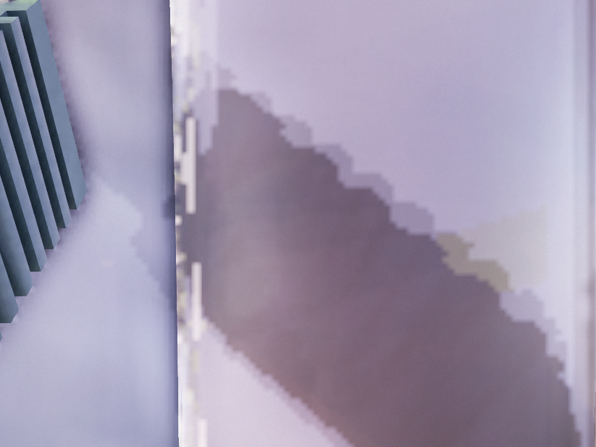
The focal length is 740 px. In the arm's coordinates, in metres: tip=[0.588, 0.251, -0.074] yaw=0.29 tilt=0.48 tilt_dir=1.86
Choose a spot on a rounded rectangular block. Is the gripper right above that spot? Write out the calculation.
Rounded rectangular block: at (416, 60)
Where the gripper would land: (365, 97)
Error right in the image: about 0.007 m
Error up in the image: about 0.004 m
Image right, in the arm's axes = (cos(yaw), sin(yaw)) = (cos(0.29), sin(0.29)) = (0.958, 0.286)
Image up, in the arm's axes = (-sin(yaw), cos(yaw)) = (-0.286, 0.958)
Move = error right * image right + error up * image up = 0.007 * (0.958, 0.286) + 0.004 * (-0.286, 0.958) = (0.006, 0.006) m
Target = tip + move = (0.588, 0.251) + (0.006, 0.006) = (0.594, 0.257) m
Length of the move = sqrt(0.006^2 + 0.006^2) = 0.008 m
Lined up (within 0.02 m)? 0.008 < 0.02, so yes
